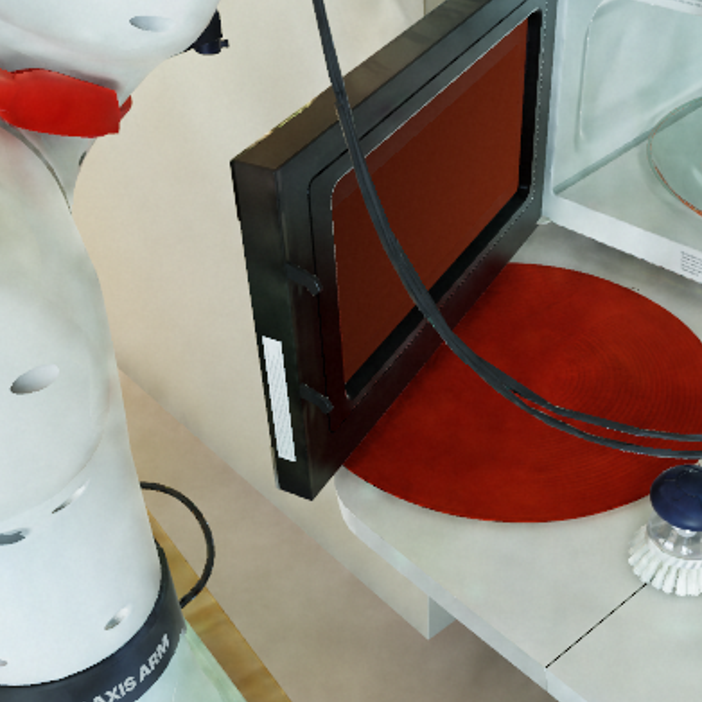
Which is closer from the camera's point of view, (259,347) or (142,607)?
(142,607)

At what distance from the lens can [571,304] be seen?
3.335 feet

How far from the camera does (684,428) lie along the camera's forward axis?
864 mm

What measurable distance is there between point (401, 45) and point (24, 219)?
50.7 cm

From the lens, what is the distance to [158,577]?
19.49 inches

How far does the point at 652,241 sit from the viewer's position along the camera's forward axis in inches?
39.86

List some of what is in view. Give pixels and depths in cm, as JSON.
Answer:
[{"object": "dish brush", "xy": [666, 544], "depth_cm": 71.5}]

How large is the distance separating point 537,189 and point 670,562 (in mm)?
468

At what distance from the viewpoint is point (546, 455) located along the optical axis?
2.777 ft

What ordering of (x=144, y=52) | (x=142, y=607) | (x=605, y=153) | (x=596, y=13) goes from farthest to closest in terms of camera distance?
(x=605, y=153) → (x=596, y=13) → (x=142, y=607) → (x=144, y=52)

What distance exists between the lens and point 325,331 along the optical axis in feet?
2.410

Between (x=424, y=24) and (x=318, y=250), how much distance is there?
0.729 feet

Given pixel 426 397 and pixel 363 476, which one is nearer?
pixel 363 476

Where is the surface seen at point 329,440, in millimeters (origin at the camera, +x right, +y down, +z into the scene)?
(-17, 69, 789)

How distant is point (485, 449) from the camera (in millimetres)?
856

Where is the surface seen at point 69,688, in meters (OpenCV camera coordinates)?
(-0.127, 0.152, 0.456)

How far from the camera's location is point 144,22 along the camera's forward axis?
13.01 inches

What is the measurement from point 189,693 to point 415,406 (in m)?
0.418
